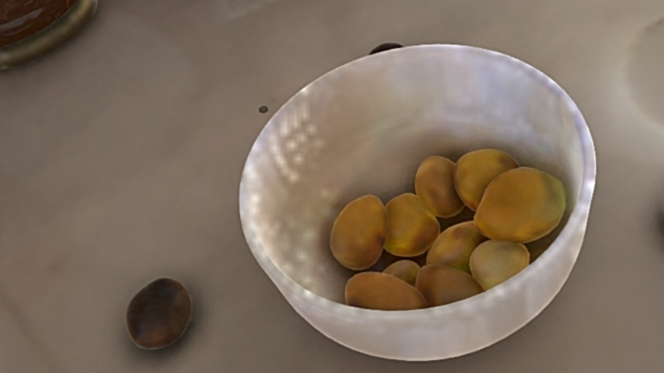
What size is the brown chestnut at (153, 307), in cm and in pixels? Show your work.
True size ≈ 2.5 cm
Endpoints: (140, 289), (177, 338)
Size in the image = √((177 − 140)² + (338 − 289)²) = 61 px
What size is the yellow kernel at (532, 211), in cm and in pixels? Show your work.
True size ≈ 2.7 cm
Endpoints: (485, 191), (558, 223)
Size in the image = √((558 − 485)² + (223 − 191)²) = 80 px
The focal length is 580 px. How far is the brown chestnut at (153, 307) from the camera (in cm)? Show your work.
Depth = focal length × true size / size in the image = 580 × 2.5 / 61 = 23.8 cm
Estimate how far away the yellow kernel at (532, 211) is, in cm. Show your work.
Depth = focal length × true size / size in the image = 580 × 2.7 / 80 = 19.6 cm
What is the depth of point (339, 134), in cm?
23.7
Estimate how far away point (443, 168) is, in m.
0.229
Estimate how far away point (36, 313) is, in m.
0.261
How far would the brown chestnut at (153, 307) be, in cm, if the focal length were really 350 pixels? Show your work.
Depth = focal length × true size / size in the image = 350 × 2.5 / 61 = 14.3 cm
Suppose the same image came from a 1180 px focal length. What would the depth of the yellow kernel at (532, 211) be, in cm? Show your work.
Depth = focal length × true size / size in the image = 1180 × 2.7 / 80 = 39.8 cm
